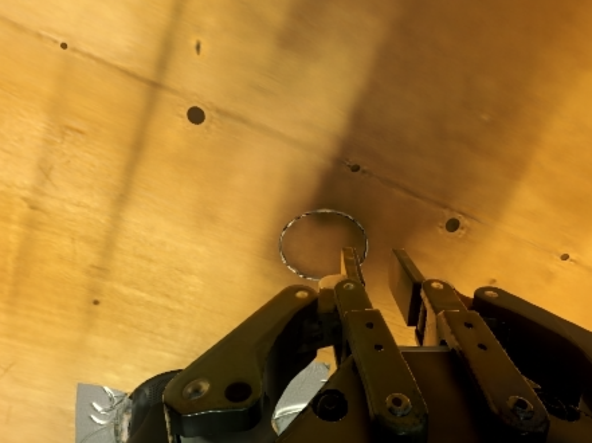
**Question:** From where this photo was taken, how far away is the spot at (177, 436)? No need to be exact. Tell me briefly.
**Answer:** Looks like 8 cm.

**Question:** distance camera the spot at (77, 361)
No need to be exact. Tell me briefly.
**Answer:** It's roughly 23 cm from the lens.

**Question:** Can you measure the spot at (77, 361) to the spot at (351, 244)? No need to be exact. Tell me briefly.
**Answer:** Somewhere around 20 cm.

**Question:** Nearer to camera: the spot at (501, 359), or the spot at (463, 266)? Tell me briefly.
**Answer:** the spot at (501, 359)

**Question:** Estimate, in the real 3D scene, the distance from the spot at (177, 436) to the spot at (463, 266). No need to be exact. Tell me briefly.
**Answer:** 18 cm

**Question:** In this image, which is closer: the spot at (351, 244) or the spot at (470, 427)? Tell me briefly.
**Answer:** The spot at (470, 427).

